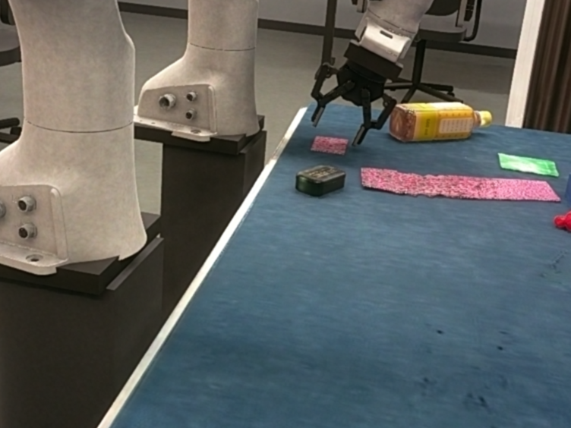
Comparing how far the spot at (x=240, y=146) and the spot at (x=257, y=350) are from the camera, the farther is the spot at (x=240, y=146).
In the comparison between the playing card at (x=386, y=175) and the spot at (x=528, y=414), the closer to the camera is the spot at (x=528, y=414).
The yellow tea bottle at (x=408, y=121) lies at roughly 1.40 metres from the camera.
The playing card at (x=386, y=175) lies at a distance from the yellow tea bottle at (x=408, y=121) of about 0.21 metres.
The distance from the spot at (x=257, y=350) to the spot at (x=528, y=414) is 0.25 metres.
Looking at the spot at (x=459, y=407) and the spot at (x=312, y=136), what sits nearer the lens is the spot at (x=459, y=407).
Along the camera's viewing axis, the spot at (x=172, y=251) is 1.39 metres out.
The spot at (x=336, y=115) lies at roughly 1.55 metres from the camera.
